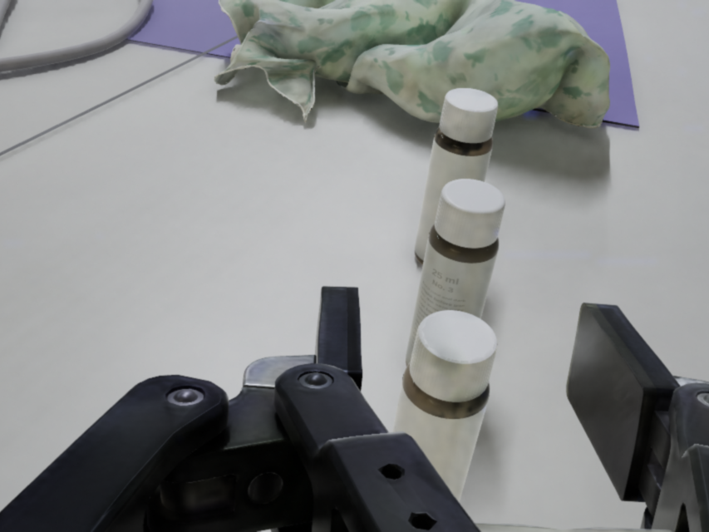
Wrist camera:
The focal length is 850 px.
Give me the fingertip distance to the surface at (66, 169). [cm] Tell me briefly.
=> The surface at (66, 169) is 28.5 centimeters away.
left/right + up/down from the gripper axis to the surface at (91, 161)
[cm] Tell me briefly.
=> Move 14.2 centimeters to the left and 2.4 centimeters down.
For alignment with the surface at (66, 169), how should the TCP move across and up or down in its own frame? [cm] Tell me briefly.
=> You'd move 15.2 centimeters to the left and 2.6 centimeters down.
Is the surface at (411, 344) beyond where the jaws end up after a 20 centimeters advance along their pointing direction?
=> No.
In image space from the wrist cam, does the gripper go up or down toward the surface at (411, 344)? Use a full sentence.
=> It has to go down to point at the surface at (411, 344).
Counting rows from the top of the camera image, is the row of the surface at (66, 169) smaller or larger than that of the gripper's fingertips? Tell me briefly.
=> The row number is smaller for the surface at (66, 169).
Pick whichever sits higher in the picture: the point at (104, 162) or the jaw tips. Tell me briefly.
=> The point at (104, 162) is higher in the picture.
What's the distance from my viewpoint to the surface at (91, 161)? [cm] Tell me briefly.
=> That's 41.0 centimeters.
